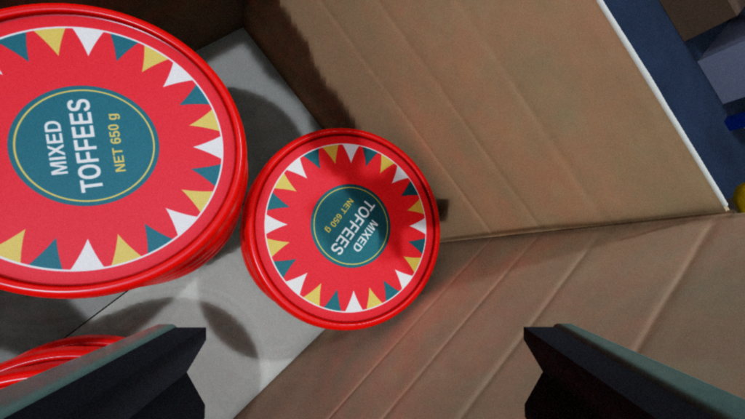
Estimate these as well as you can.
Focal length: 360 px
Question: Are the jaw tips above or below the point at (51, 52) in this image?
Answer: below

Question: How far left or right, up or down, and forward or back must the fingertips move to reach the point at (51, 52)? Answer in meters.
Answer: left: 0.256, up: 0.172 and forward: 0.185

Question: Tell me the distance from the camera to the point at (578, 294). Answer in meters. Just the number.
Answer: 0.271

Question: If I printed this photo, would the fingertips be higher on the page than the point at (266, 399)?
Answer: yes

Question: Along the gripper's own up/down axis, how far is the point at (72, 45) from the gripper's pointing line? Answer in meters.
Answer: up: 0.181

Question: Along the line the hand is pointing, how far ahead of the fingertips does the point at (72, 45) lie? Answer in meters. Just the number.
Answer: 0.190

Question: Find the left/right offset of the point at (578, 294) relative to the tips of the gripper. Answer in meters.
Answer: right: 0.155

